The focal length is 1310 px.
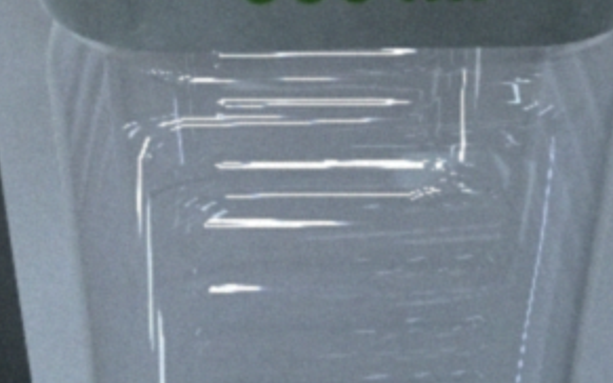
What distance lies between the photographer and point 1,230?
0.019 metres

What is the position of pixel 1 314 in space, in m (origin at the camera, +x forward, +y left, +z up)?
(0.019, 0.004, -0.002)

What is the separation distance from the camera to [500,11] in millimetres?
121

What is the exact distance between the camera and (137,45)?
0.405 ft

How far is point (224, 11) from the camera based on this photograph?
0.120 meters

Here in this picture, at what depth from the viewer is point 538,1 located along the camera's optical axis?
0.121 metres

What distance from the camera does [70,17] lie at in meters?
0.126

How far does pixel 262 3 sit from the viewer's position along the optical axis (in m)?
0.120

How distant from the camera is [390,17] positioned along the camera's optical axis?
0.121 m

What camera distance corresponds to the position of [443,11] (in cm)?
12.1
